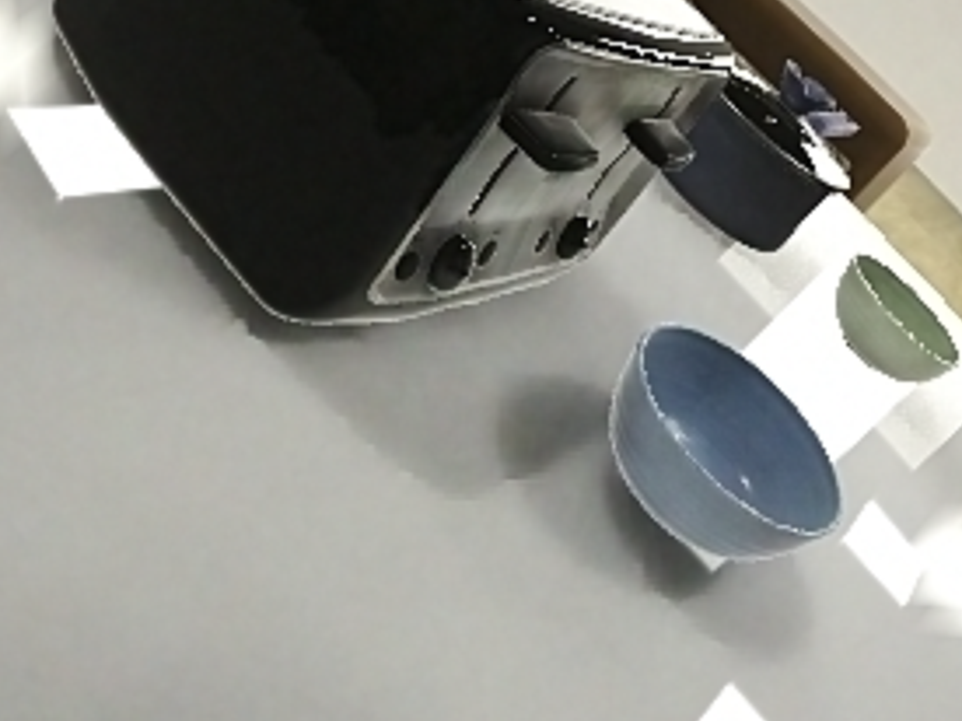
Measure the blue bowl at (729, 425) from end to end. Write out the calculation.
Actual size: about 11.7 cm
Edge pixels: (626, 362), (807, 544)
Size in the image = sqrt((807 - 626)^2 + (544 - 362)^2) = 257 px
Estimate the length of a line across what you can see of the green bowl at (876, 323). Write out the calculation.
Actual size: about 11.6 cm
Edge pixels: (840, 278), (939, 377)
Size in the image = sqrt((939 - 840)^2 + (377 - 278)^2) = 140 px
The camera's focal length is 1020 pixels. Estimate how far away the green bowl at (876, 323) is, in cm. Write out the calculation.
Distance = focal length * actual size / size in the image = 1020 * 11.6 / 140 = 84.5 cm
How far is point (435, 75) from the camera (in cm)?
35.2
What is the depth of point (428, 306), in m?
0.456
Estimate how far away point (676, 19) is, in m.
0.487
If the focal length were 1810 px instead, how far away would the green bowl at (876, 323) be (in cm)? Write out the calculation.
Distance = focal length * actual size / size in the image = 1810 * 11.6 / 140 = 150.0 cm
